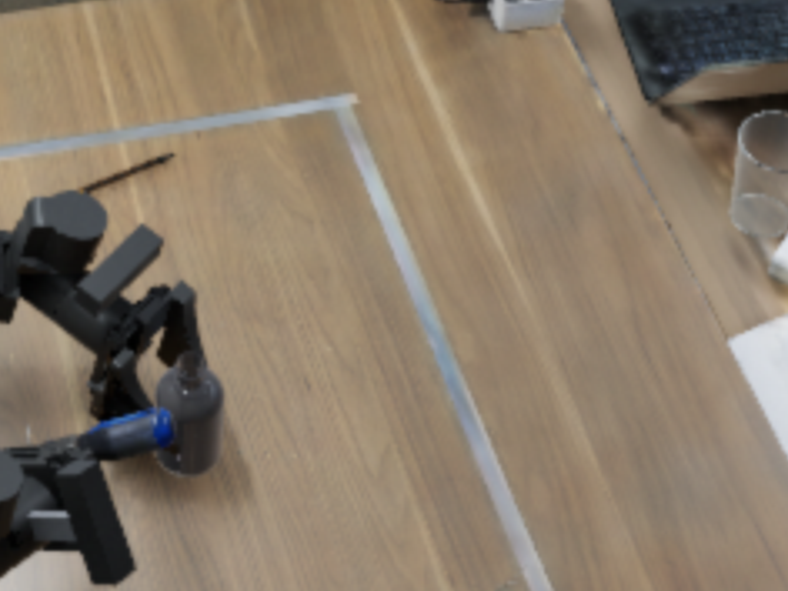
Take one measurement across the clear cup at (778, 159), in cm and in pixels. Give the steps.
True size ≈ 12.8 cm
Edges: (769, 236), (784, 113)
Size in the image = sqrt((784 - 769)^2 + (236 - 113)^2) = 124 px
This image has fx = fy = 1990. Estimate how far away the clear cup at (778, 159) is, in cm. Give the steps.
Distance = focal length * true size / size in the image = 1990 * 12.8 / 124 = 205.4 cm
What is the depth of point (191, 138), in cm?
211.8
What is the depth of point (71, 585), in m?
1.742
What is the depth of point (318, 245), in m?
2.006
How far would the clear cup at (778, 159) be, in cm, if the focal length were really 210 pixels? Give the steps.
Distance = focal length * true size / size in the image = 210 * 12.8 / 124 = 21.7 cm
